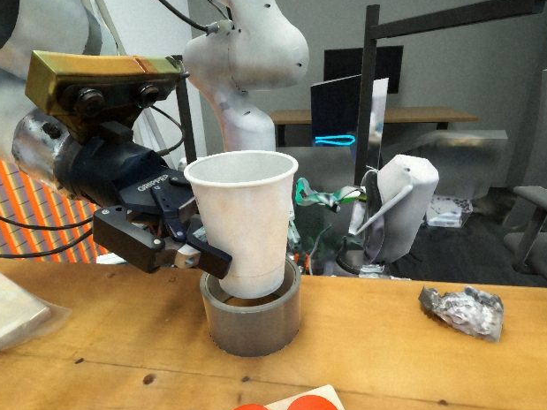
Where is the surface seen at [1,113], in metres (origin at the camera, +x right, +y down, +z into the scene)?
(-0.242, -0.081, 0.275)

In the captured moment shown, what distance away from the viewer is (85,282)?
368 mm

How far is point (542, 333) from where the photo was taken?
0.901 ft

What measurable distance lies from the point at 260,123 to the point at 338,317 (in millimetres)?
421

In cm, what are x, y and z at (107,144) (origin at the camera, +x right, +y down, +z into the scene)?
(-14.6, -5.3, 27.2)

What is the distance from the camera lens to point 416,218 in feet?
1.788

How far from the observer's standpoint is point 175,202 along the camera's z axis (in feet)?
0.888

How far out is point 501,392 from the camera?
0.744ft

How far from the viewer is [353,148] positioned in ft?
6.381

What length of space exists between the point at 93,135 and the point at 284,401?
0.262 m

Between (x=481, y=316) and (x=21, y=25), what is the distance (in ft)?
1.467

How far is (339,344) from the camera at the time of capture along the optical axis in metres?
0.272

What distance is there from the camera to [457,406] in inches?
8.62

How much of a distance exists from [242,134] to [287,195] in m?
0.400

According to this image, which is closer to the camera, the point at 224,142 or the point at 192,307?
the point at 192,307

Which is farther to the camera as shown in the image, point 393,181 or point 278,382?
point 393,181

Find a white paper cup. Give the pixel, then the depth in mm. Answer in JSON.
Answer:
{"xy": [254, 211], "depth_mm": 219}

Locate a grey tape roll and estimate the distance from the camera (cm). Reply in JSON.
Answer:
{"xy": [264, 330], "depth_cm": 25.2}

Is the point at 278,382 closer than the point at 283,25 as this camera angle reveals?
Yes
